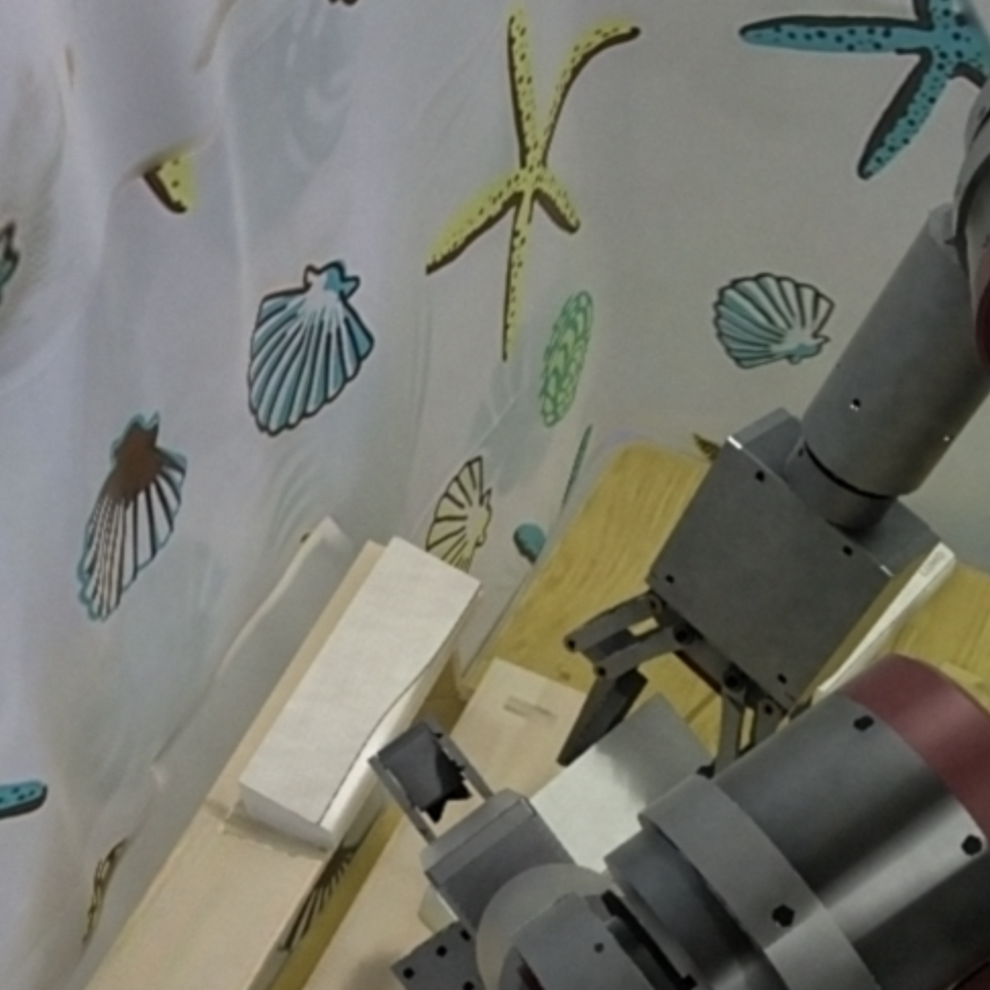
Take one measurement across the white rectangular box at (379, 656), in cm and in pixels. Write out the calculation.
True size ≈ 16.3 cm
Opposite edges: (278, 828), (438, 558)
Size in pixels = √((438 - 278)² + (828 - 558)²) = 314 px
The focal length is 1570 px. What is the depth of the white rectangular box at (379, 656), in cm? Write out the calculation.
Distance from the camera = focal length × true size / size in pixels = 1570 × 16.3 / 314 = 81.5 cm
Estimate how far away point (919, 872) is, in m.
0.31
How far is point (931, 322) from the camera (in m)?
0.51
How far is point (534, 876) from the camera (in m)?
0.45
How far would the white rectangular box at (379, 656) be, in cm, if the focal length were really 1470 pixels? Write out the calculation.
Distance from the camera = focal length × true size / size in pixels = 1470 × 16.3 / 314 = 76.3 cm
